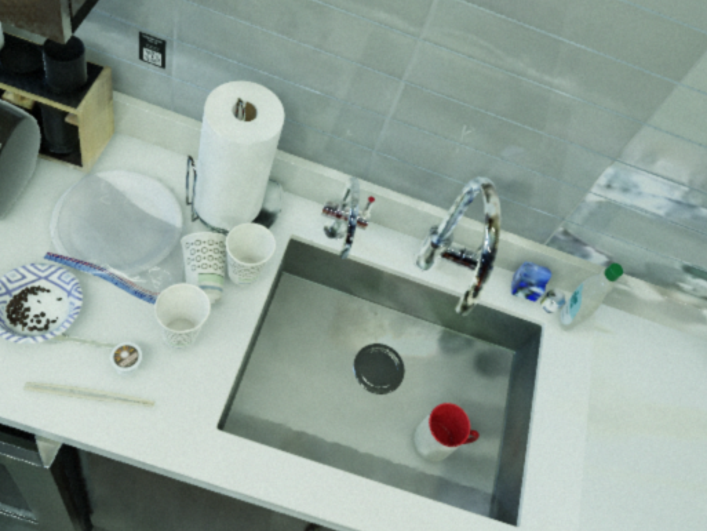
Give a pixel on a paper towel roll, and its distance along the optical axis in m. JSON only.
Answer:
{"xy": [241, 189], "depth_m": 1.398}

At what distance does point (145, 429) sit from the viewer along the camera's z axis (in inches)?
53.49

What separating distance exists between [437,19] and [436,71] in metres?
0.109

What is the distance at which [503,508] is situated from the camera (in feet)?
5.029

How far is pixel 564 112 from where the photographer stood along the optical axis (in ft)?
4.116

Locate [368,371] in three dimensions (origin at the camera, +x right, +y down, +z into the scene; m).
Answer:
(0.037, 0.219, 1.672)

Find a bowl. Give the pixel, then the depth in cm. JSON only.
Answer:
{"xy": [59, 304], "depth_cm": 142.2}

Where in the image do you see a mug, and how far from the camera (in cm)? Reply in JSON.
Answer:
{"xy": [438, 432], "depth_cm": 163.4}

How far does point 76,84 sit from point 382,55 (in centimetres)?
56.0

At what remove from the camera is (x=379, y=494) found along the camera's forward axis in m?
1.389

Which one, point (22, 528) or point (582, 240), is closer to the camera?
point (582, 240)

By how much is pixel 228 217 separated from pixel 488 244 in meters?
0.519

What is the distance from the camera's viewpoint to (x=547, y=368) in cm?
157.1

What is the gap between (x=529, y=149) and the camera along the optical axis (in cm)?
135.4

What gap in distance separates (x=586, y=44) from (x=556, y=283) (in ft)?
2.147

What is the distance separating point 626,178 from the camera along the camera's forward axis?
1.349m

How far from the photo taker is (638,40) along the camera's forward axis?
109.1cm

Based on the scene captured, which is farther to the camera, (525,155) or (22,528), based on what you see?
(22,528)

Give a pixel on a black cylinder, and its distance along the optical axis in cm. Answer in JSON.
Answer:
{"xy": [69, 73], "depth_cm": 135.7}

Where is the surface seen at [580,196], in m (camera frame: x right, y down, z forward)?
(0.433, -0.132, 1.424)
